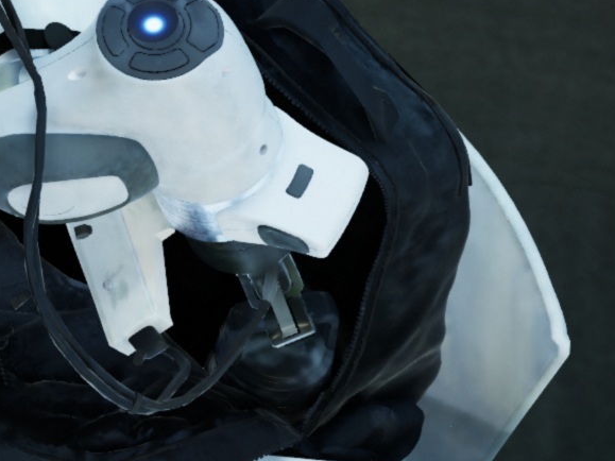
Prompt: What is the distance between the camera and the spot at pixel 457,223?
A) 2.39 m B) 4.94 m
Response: A

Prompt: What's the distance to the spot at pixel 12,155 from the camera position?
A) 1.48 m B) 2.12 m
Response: B

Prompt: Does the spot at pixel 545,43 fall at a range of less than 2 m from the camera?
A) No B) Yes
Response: A

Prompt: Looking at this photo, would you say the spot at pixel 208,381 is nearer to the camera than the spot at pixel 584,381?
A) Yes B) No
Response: A

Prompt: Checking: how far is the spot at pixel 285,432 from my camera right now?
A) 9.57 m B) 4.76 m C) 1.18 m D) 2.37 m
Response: D

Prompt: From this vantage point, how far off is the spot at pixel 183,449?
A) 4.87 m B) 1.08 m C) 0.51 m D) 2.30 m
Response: D

